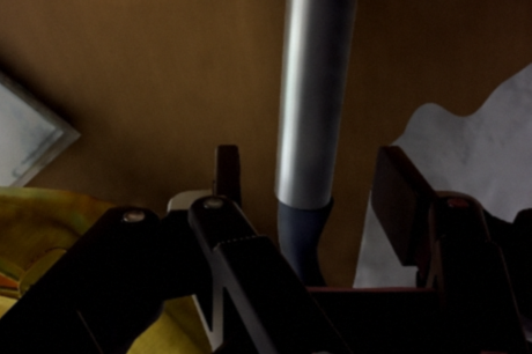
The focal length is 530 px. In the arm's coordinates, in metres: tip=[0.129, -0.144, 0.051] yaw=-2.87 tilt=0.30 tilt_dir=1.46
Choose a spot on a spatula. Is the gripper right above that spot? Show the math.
Spatula: at (323, 69)
Going straight down, the gripper lands at: (304, 136)
Gap right in the image ~ 0.003 m
Gap up in the image ~ 0.025 m
Image right, in the arm's axes = (cos(yaw), sin(yaw)) = (cos(-2.87), sin(-2.87)) = (-0.963, -0.268)
Image up, in the arm's axes = (-sin(yaw), cos(yaw)) = (0.268, -0.963)
Move = gap right * image right + gap up * image up = 0.003 * (-0.963, -0.268) + 0.025 * (0.268, -0.963) = (0.004, -0.025) m
Goal = tip + move = (0.129, -0.144) + (0.004, -0.025) = (0.133, -0.169) m
Distance to move = sqrt(0.004**2 + (-0.025)**2) = 0.025 m
Lined up (within 0.02 m)? 0.025 >= 0.02, so no
